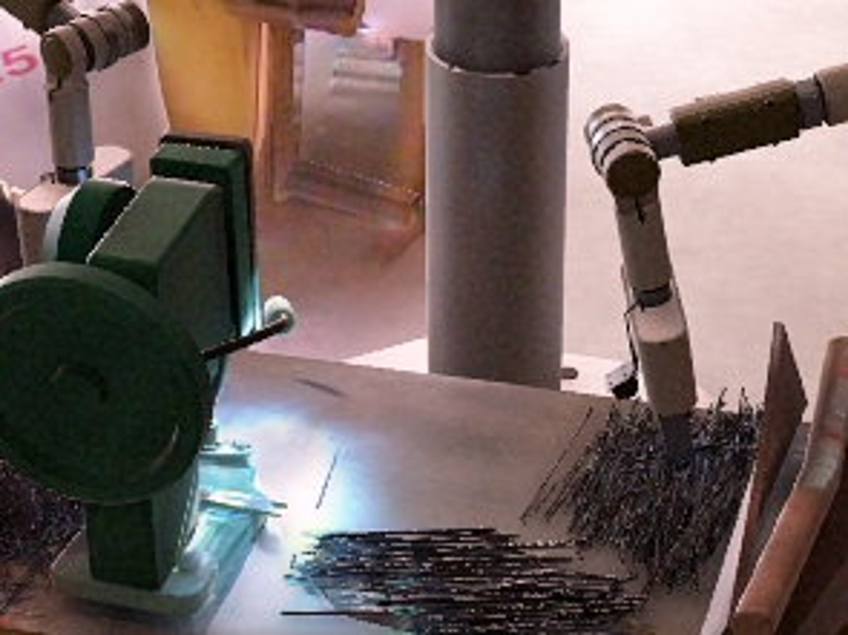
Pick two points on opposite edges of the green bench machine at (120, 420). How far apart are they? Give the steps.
Real span: about 38.3 cm
Endpoints: (111, 620), (132, 188)
Span in pixels = sqrt((132 - 111)^2 + (620 - 188)^2) = 433 px
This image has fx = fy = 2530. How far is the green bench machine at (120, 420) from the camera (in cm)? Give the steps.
Depth = focal length * real span / span in pixels = 2530 * 38.3 / 433 = 223.8 cm
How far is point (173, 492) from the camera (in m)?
2.229
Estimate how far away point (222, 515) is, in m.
2.333
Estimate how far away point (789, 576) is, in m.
2.116
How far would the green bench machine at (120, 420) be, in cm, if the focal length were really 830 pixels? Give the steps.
Depth = focal length * real span / span in pixels = 830 * 38.3 / 433 = 73.4 cm
